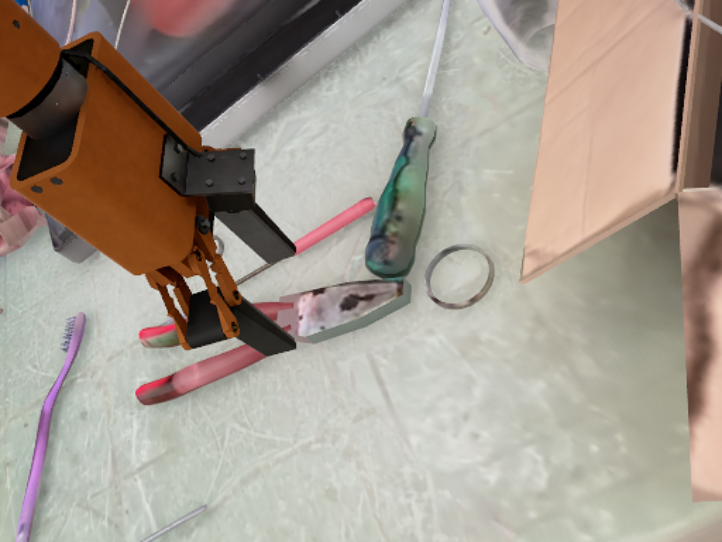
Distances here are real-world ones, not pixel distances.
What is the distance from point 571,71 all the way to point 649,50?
0.068 m

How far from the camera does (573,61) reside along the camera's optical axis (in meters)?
0.420

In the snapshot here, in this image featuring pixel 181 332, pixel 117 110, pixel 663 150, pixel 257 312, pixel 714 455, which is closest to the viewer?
pixel 714 455

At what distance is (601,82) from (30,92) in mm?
255

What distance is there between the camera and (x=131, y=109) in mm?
372

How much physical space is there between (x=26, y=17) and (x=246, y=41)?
1.051 feet

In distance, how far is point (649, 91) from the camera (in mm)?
339

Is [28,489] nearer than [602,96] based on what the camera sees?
No

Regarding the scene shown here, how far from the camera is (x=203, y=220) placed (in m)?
0.408

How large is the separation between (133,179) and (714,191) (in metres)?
0.236

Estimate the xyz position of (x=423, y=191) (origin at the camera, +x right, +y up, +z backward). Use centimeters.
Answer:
(4.0, 5.2, -52.7)

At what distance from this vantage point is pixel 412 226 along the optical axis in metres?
0.509

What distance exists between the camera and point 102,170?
340mm

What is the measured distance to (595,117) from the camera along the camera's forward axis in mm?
376

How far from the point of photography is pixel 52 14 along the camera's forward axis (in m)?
0.625

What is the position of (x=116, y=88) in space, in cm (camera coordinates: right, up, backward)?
(-11.3, 8.4, -36.5)

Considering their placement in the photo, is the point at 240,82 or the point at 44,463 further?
the point at 240,82
